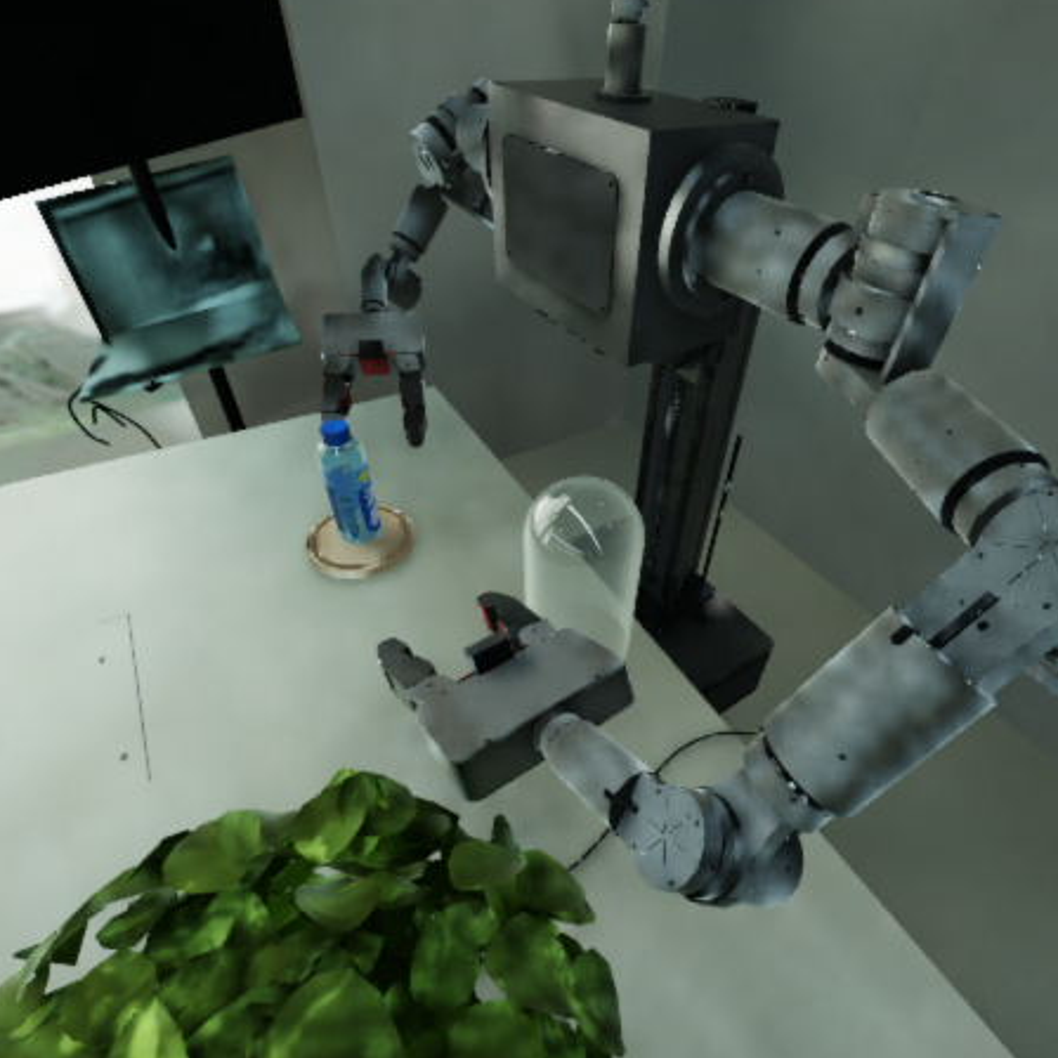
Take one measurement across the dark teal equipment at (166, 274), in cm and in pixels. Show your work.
Physical size ≈ 40.7 cm
Opposite edges: (80, 296), (264, 250)
Apparent size = √((264 - 80)² + (296 - 250)²) = 190 px
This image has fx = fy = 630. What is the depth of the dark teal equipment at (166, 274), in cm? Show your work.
Distance from the camera = focal length · physical size / apparent size = 630 · 40.7 / 190 = 135.0 cm
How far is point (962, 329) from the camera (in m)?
1.46
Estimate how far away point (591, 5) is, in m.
1.72
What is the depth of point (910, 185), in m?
1.45
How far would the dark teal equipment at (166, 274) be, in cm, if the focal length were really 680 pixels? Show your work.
Distance from the camera = focal length · physical size / apparent size = 680 · 40.7 / 190 = 145.7 cm
